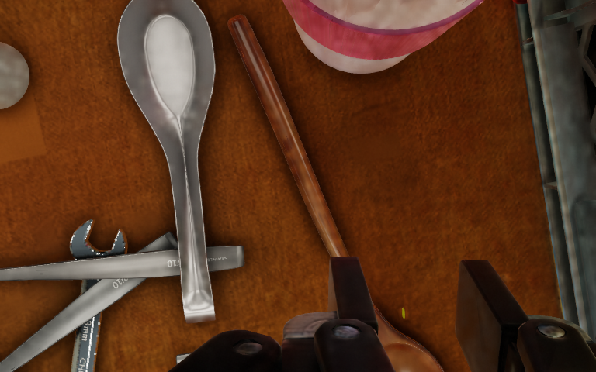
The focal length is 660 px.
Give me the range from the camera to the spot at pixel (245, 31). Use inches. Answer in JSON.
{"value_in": 12.6}

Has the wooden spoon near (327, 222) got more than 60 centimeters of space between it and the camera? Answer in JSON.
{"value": false}

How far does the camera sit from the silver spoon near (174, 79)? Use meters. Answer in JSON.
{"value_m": 0.324}

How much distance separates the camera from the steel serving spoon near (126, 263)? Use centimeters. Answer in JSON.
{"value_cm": 32.0}

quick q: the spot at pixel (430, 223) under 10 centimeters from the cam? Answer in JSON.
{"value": false}

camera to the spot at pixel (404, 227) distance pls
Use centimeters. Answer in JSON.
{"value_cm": 33.3}

